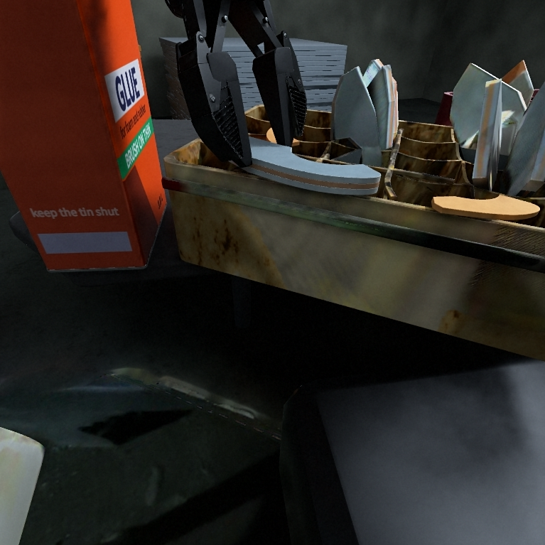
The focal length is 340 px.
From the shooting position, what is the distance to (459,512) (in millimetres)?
281

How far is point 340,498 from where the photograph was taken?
0.943ft

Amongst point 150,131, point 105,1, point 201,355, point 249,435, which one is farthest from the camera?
point 201,355

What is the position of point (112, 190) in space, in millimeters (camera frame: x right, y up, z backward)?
(-156, 81, -329)

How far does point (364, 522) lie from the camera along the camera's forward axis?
10.77 inches

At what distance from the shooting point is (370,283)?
12.58 inches

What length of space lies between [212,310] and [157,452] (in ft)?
1.13

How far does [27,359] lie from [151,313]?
0.26 meters

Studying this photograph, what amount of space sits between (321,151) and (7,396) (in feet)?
2.35

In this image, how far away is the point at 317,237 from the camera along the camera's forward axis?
0.31 metres

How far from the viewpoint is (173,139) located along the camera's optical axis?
0.78 metres

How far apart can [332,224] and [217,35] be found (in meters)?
0.17

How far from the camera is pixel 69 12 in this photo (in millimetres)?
245

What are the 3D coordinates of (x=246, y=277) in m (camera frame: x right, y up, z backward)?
(-0.029, -0.005, -0.377)

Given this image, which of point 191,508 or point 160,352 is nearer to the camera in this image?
point 191,508

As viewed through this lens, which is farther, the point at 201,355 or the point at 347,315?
the point at 347,315

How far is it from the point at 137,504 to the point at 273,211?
494mm

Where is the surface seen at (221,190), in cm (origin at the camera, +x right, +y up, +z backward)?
(-4.8, 7.7, -31.5)

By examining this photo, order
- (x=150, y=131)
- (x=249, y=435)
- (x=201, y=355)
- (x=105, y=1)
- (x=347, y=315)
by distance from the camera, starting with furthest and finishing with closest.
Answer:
1. (x=347, y=315)
2. (x=201, y=355)
3. (x=249, y=435)
4. (x=150, y=131)
5. (x=105, y=1)

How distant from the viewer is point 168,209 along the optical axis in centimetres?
50.5

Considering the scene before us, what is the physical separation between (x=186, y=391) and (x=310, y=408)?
37.6cm

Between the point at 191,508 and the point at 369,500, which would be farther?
the point at 191,508

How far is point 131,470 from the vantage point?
541mm
